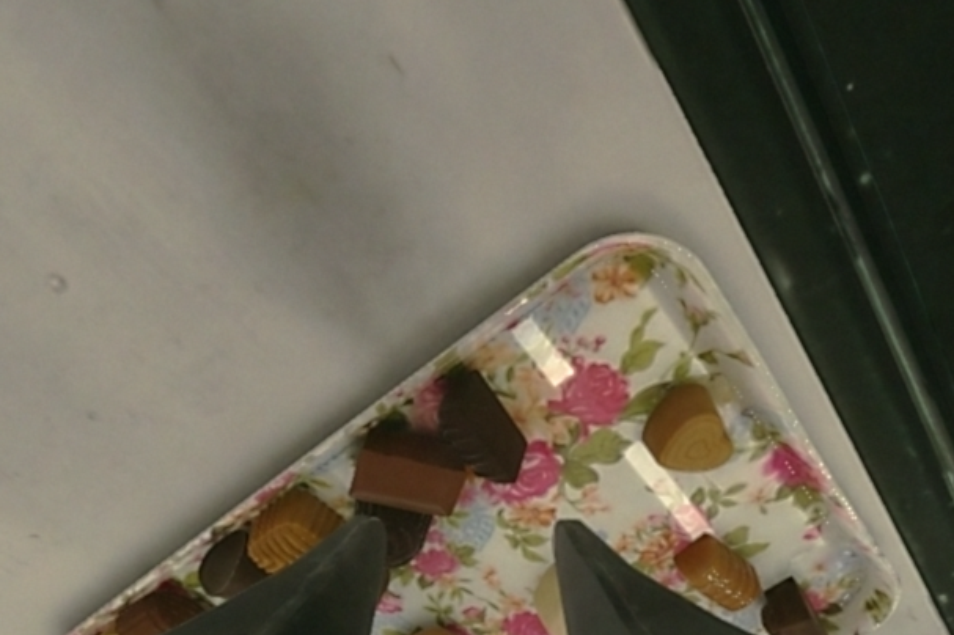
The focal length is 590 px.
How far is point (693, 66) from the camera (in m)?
0.172
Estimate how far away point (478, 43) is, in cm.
15.3
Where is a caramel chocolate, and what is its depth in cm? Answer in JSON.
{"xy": [703, 565], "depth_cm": 22.4}
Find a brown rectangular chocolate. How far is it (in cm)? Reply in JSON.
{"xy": [429, 472], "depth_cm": 19.3}
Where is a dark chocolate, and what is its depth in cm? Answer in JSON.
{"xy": [796, 616], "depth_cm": 23.3}
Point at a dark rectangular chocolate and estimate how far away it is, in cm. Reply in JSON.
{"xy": [473, 407], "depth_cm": 18.1}
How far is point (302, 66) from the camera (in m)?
0.153
